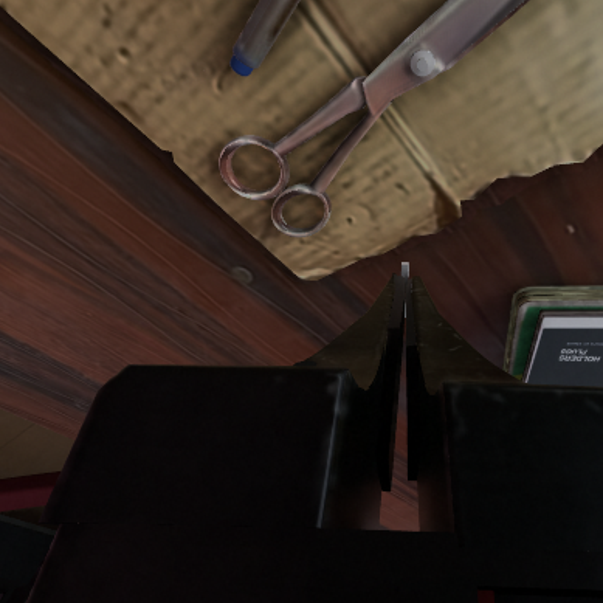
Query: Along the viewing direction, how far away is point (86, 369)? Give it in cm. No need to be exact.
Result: 32
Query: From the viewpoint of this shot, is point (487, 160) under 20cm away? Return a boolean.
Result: True
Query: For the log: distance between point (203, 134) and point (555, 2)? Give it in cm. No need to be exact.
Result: 13
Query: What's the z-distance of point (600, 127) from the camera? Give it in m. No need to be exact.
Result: 0.13
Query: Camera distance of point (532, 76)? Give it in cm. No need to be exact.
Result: 12
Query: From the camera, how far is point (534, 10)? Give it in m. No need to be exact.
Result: 0.11
